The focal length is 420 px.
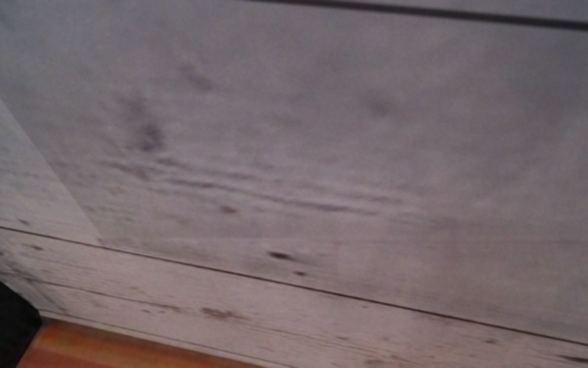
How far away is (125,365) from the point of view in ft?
0.828

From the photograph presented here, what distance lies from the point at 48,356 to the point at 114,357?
0.133 ft

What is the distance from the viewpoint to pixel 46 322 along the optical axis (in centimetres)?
27.0

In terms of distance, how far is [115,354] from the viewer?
257mm

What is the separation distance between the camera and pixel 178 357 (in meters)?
0.254

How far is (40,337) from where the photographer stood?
264mm

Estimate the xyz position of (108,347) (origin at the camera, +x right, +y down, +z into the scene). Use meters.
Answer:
(-0.114, 0.100, 0.259)

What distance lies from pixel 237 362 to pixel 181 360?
3.4 centimetres

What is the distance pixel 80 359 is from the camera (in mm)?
255

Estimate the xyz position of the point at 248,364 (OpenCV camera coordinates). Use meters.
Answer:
(-0.027, 0.107, 0.251)

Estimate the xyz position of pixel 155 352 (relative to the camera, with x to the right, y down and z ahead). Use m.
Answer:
(-0.084, 0.102, 0.257)

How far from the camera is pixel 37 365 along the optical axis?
0.833 ft

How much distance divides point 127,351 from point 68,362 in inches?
1.37

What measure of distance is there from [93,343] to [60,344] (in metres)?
0.021

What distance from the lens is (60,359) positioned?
0.256 metres

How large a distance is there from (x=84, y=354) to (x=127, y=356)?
0.027 meters

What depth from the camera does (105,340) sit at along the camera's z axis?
0.859 ft
